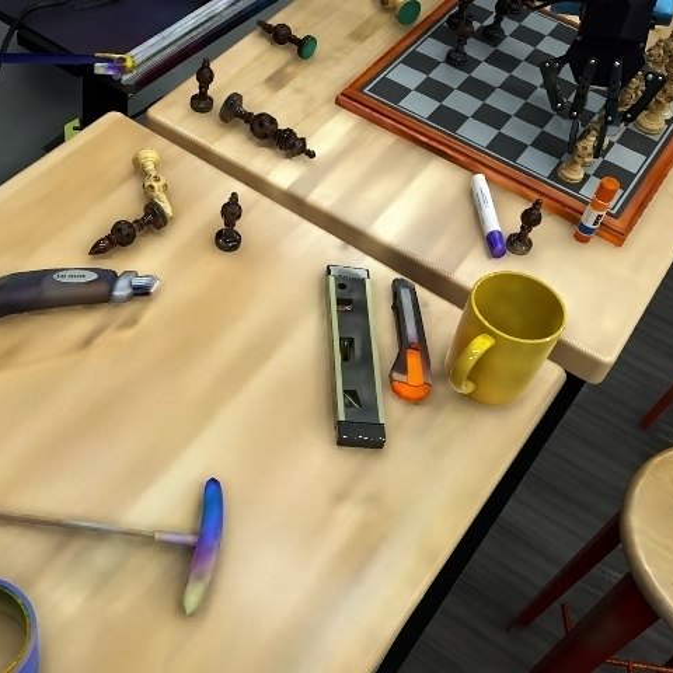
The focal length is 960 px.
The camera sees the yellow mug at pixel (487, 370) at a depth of 87 centimeters.
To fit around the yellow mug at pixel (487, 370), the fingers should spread 8 centimeters.
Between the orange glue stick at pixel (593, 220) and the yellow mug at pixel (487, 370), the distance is 28 centimeters.
